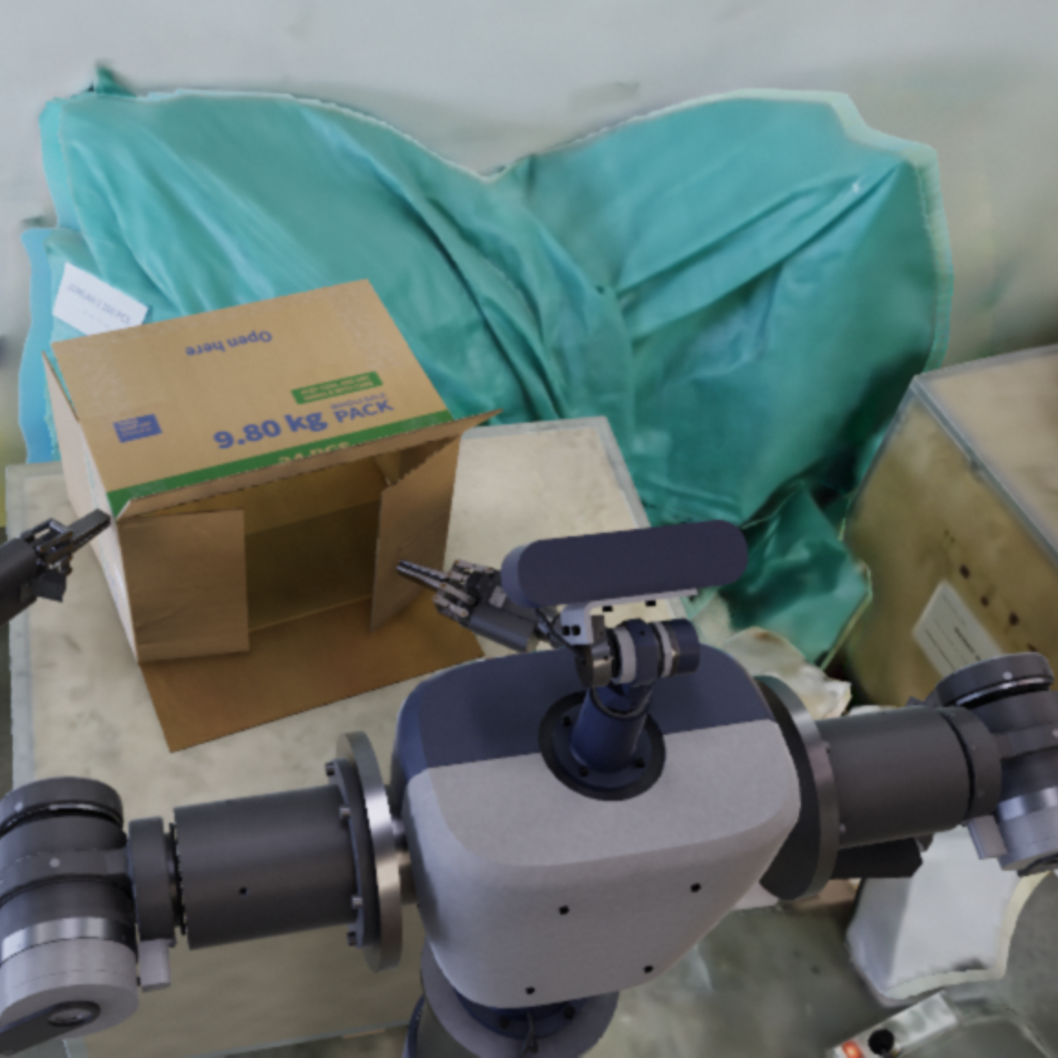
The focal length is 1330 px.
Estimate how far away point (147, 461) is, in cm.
158.2
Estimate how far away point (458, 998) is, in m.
1.221
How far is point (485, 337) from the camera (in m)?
2.191
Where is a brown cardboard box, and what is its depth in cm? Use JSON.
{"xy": [292, 572], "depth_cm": 185.8}
